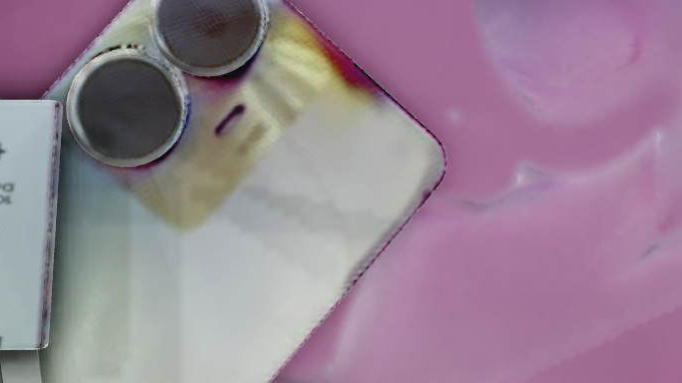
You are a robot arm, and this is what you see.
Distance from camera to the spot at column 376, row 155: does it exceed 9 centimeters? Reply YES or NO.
YES
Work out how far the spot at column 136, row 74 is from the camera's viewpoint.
22.0 centimeters
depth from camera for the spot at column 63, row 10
22.4 centimeters
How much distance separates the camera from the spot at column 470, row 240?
23.1 centimeters
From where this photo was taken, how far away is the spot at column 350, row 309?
22.8 centimeters
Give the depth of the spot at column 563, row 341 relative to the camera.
23.2 centimeters
